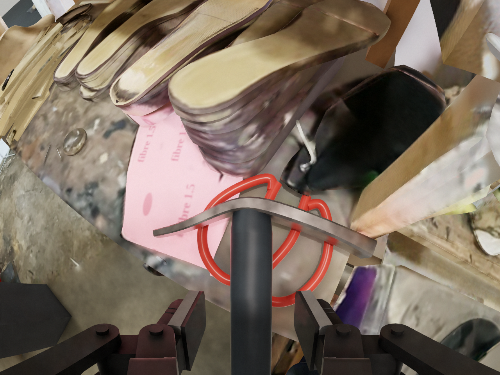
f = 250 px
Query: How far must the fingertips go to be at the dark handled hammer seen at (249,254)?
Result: 6.0 cm
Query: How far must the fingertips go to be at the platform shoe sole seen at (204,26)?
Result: 26.6 cm
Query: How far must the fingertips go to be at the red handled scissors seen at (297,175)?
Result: 13.2 cm
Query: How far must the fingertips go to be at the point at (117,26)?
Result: 41.0 cm
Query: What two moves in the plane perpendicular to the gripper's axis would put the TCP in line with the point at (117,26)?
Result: left by 20.4 cm, up by 31.0 cm
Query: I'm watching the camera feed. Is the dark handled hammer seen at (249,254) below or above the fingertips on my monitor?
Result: above
